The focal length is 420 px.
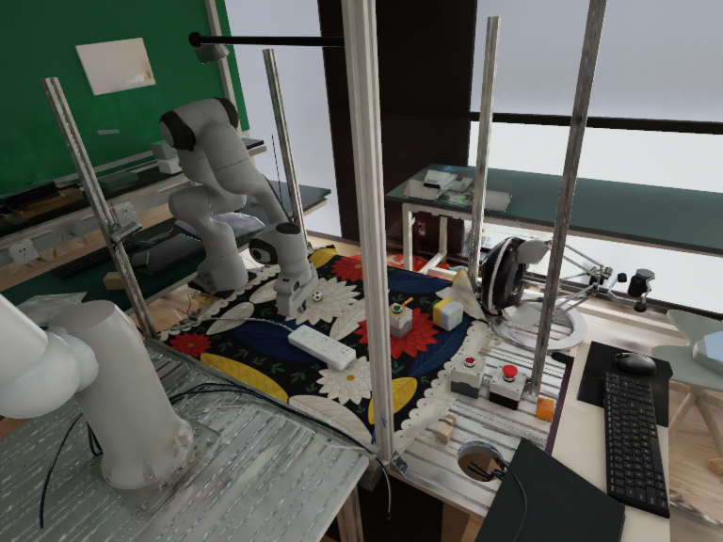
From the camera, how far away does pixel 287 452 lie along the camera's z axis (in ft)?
2.991

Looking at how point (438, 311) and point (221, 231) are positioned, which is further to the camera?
point (221, 231)

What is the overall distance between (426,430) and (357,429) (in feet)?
0.560

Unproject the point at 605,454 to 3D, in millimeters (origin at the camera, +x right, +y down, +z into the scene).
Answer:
(531, 400, 914)

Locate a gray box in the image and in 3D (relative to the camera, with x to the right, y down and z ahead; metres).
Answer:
[403,327], at (0.130, 0.177, 1.308)

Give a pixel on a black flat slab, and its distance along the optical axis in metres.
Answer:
[570,504], 0.824 metres

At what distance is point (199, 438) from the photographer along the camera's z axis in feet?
3.080

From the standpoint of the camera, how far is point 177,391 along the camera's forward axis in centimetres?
110.0

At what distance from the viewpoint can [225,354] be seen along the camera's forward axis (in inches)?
51.62

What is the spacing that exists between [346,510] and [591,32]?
3.367 ft

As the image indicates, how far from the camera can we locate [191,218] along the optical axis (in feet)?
4.626

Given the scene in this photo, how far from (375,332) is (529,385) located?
555 millimetres

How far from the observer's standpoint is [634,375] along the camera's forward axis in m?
1.119

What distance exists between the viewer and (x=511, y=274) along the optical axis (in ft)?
4.057

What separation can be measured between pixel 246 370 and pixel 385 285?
0.709 meters

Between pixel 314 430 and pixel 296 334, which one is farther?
pixel 296 334

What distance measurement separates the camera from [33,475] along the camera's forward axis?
91.3 cm

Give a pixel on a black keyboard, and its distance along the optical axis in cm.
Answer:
(643, 453), 91.0 cm

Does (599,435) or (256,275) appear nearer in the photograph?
(599,435)

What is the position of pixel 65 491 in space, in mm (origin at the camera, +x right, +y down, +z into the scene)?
(-610, 455, 867)
